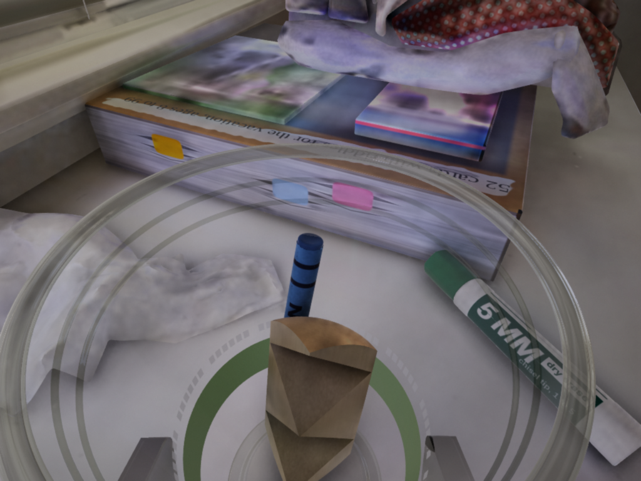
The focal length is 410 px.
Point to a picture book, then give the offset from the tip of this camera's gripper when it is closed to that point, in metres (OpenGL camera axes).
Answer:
[220, 66], offset (-0.078, 0.203, -0.220)

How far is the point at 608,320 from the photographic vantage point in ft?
0.705

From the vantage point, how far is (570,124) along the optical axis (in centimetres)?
22.8

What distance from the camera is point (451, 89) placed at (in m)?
0.256

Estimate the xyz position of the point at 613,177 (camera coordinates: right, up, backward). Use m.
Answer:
(0.232, 0.050, -0.322)

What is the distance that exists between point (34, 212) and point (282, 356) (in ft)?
0.786

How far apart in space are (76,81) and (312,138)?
0.520 ft

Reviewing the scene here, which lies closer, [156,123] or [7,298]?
[7,298]

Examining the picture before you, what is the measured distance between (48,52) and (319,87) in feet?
0.656

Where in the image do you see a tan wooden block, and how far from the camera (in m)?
(325, 362), 0.123 m

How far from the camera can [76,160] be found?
1.057 ft

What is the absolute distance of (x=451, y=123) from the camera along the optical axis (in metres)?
0.249

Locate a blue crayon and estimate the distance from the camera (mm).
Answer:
(298, 303), 123 mm

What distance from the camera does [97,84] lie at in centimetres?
27.9

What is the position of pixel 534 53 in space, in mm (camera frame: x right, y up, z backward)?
(116, 102, -222)

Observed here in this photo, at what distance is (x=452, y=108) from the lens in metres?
0.266

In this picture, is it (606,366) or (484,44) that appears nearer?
(606,366)

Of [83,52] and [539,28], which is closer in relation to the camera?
[539,28]

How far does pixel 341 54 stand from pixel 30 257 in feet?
0.691

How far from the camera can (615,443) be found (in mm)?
153
